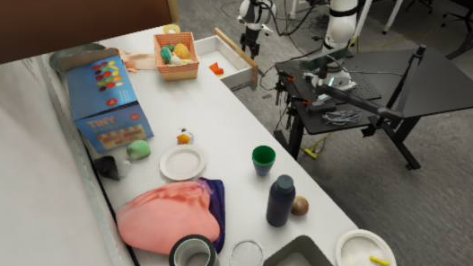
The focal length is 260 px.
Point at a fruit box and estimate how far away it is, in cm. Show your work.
Position in the image: (189, 73)
Edge pixels: (155, 54), (195, 50)
Size in the image = sqrt((195 - 155)**2 + (54 - 50)**2) = 40 px
Real size ~ 18.2 cm
Depth = focal length * real size / size in the image = 260 * 18.2 / 40 = 118.3 cm
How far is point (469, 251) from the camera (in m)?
1.735
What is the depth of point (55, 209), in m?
0.458
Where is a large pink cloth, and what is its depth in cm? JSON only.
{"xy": [169, 208], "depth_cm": 77.0}
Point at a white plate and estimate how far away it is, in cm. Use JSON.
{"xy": [350, 261], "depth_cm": 76.2}
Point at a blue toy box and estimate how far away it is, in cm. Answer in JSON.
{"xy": [112, 93], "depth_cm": 85.5}
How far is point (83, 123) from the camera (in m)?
0.809
